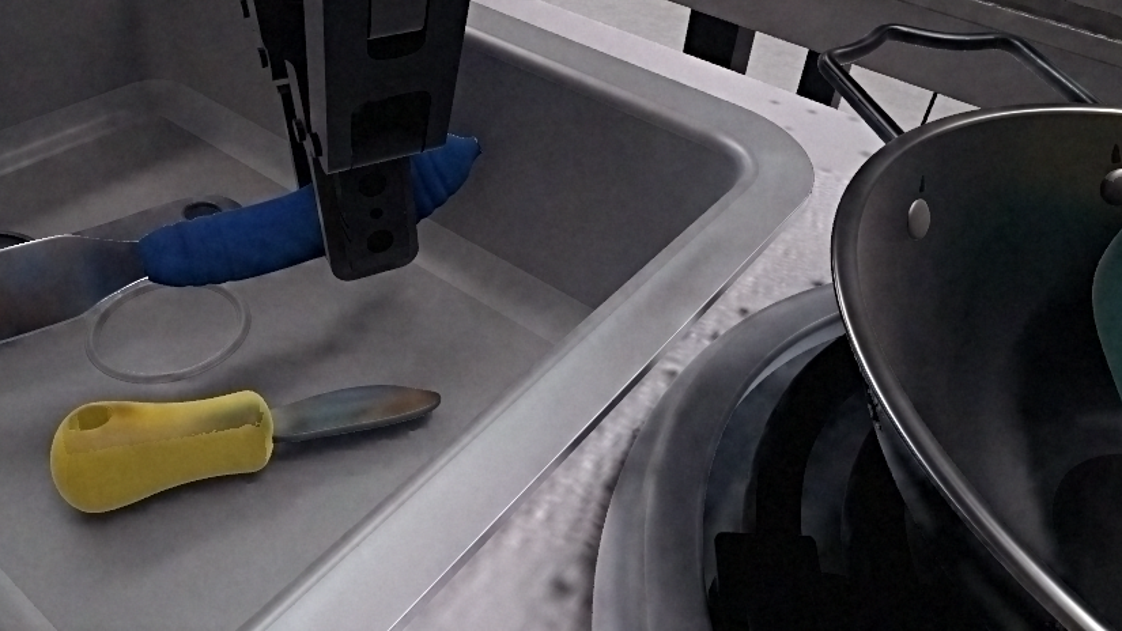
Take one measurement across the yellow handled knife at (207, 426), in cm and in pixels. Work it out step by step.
Real span ~ 6.8 cm
Endpoints: (51, 469), (367, 384)
Span in pixels = sqrt((367 - 51)**2 + (469 - 384)**2) = 327 px
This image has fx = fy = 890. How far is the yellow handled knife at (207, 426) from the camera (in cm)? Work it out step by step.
Depth = focal length * real span / span in pixels = 890 * 6.8 / 327 = 18.5 cm
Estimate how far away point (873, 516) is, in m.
0.10
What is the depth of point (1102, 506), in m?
0.10
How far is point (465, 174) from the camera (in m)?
0.23
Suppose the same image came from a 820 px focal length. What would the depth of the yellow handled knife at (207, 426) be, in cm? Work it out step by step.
Depth = focal length * real span / span in pixels = 820 * 6.8 / 327 = 17.1 cm
